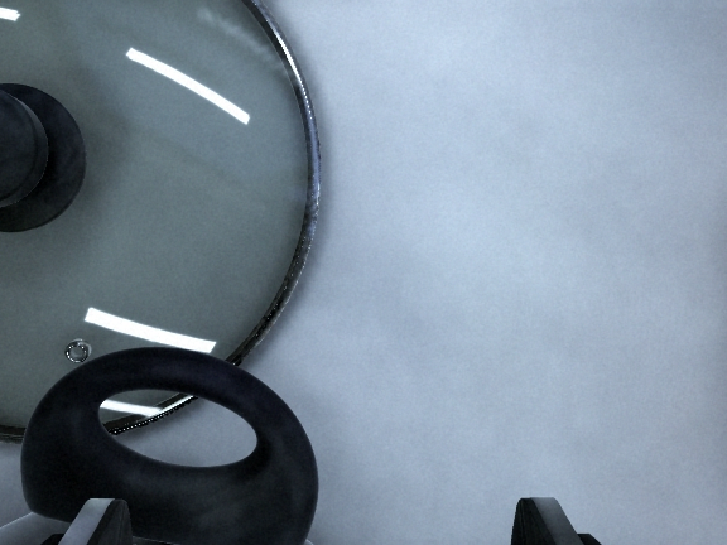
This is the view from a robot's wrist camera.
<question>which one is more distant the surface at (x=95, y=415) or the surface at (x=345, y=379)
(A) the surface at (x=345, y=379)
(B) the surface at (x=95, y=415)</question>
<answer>A</answer>
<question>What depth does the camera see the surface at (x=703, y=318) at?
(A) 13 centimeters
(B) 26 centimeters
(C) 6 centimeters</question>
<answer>B</answer>
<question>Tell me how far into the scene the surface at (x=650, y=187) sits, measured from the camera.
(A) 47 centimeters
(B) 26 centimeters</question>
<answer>B</answer>
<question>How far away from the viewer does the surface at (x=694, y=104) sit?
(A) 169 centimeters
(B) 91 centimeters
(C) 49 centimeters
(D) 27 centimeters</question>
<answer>D</answer>
